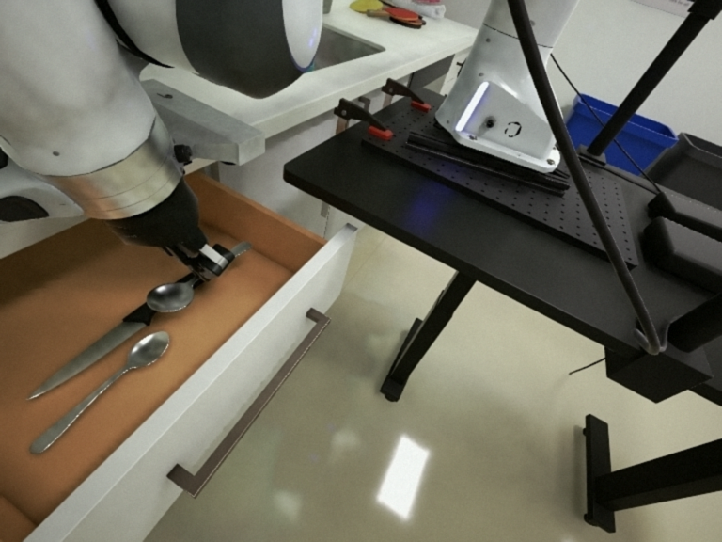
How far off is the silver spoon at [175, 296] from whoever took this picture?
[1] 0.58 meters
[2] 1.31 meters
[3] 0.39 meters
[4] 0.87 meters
3
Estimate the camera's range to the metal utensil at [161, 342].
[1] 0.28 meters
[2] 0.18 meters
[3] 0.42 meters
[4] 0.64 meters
3
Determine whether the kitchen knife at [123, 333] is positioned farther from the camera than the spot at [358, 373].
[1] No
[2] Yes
1
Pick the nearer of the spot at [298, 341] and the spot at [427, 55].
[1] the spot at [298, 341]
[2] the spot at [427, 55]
1
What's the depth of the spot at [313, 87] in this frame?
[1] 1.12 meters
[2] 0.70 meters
2
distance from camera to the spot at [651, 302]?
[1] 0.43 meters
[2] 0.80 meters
1
